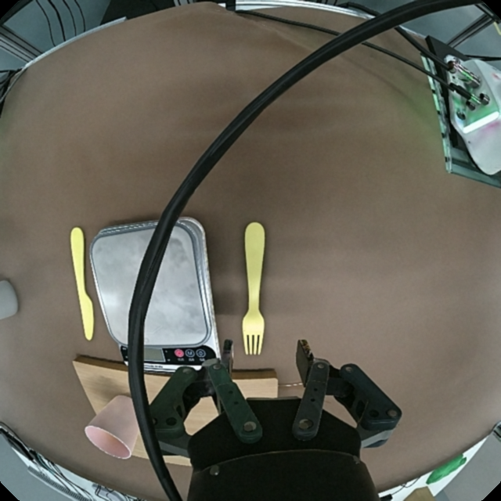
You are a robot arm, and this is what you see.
Along its own axes, the gripper should go toward point column 109, row 369 by 22.3 centimetres left and 11.1 centimetres down.
The displacement from the fingertips to the yellow knife at column 78, row 264 in the end-effector frame is 25.0 centimetres left, 4.8 centimetres up and 8.8 centimetres forward.
Relative to the gripper's fingertips, the pink cup at column 107, row 436 is positioned 23.3 centimetres left, 21.3 centimetres down and 1.5 centimetres forward.
Relative to the gripper, the yellow fork at column 249, row 327 is on the left.
To line up on point column 246, row 97, the camera view shows the gripper should go up.
The lateral shift required before the jaws line up with point column 246, row 97 is 1.5 centimetres left.
Right now, point column 304, row 310 is 11.0 centimetres from the gripper tips.
